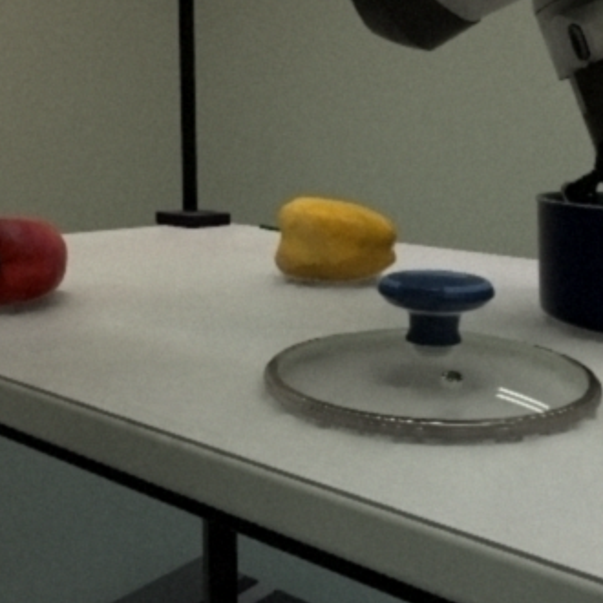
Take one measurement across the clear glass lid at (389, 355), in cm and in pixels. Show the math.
Actual size ~ 16.0 cm
Endpoints: (276, 355), (565, 355)
Apparent size = 565 - 276 = 289 px
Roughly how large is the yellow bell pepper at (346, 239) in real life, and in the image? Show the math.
Actual size ~ 9.5 cm
Endpoints: (281, 239), (396, 239)
Apparent size = 396 - 281 = 115 px
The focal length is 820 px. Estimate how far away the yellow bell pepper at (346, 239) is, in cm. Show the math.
Depth = focal length * actual size / apparent size = 820 * 9.5 / 115 = 67.7 cm
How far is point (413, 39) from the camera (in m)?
0.480
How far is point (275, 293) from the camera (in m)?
0.645
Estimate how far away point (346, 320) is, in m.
0.560
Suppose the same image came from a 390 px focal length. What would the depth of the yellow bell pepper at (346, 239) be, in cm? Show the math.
Depth = focal length * actual size / apparent size = 390 * 9.5 / 115 = 32.2 cm
